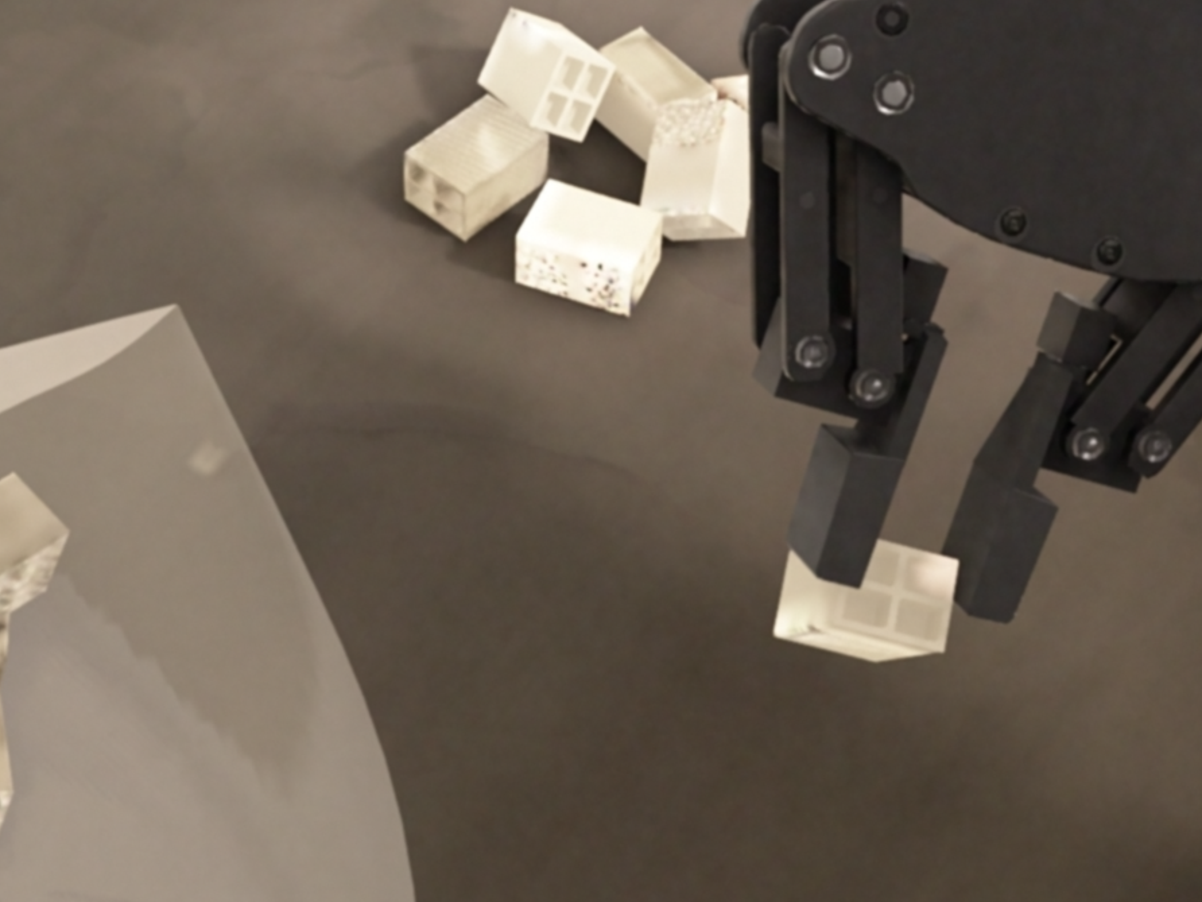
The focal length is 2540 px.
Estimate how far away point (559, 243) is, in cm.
49.7
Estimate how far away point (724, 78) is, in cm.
53.0
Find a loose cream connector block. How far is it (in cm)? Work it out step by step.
Pixel: (475, 186)
Endpoints: (419, 208), (530, 125)
Size in the image = sqrt((530 - 419)^2 + (208 - 125)^2) = 139 px
Real size: about 2.8 cm
Depth = focal length * real size / size in the image = 2540 * 2.8 / 139 = 51.2 cm
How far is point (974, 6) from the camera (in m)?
0.336
